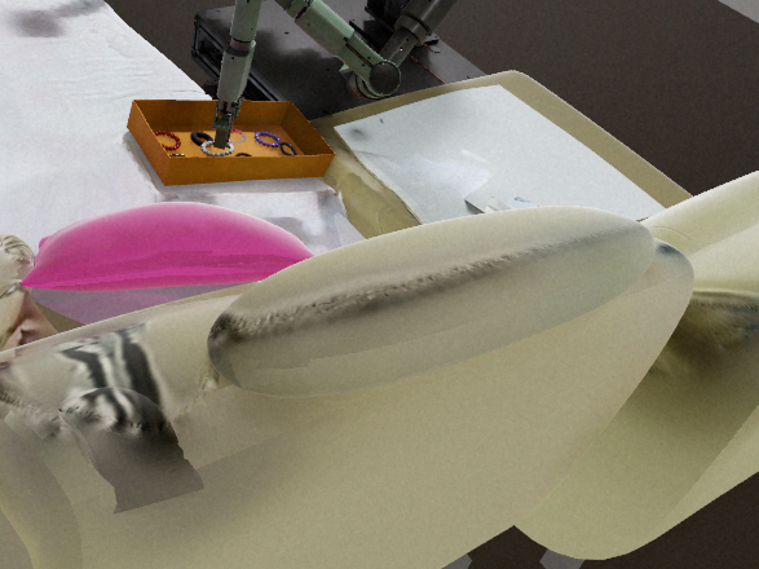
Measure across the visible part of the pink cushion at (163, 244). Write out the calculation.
Physical span: about 35.3 cm
Edges: (39, 253), (294, 236)
Span in the image = sqrt((294 - 39)^2 + (253 - 236)^2) = 256 px
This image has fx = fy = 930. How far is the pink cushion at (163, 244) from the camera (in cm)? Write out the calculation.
Depth = focal length * physical span / span in the image = 930 * 35.3 / 256 = 128.2 cm
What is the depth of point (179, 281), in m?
1.252
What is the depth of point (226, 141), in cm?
182.7
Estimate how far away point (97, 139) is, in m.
1.843
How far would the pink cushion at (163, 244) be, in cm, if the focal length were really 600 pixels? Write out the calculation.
Depth = focal length * physical span / span in the image = 600 * 35.3 / 256 = 82.7 cm
